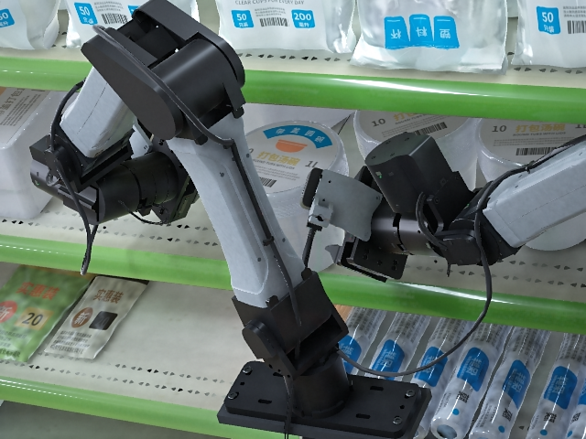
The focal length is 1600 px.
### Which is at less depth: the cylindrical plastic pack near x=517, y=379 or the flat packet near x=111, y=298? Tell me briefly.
That's the cylindrical plastic pack.

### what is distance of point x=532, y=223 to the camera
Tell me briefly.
The camera is 148 cm from point x=532, y=223.

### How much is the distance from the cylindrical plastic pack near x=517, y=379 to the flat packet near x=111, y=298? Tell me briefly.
About 63 cm.

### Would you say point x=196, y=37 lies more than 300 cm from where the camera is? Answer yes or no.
No

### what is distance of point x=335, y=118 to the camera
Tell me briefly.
I'd estimate 204 cm.

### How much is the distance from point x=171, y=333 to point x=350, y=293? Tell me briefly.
Around 48 cm, point to point.

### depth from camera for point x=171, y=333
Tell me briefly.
Looks like 222 cm.

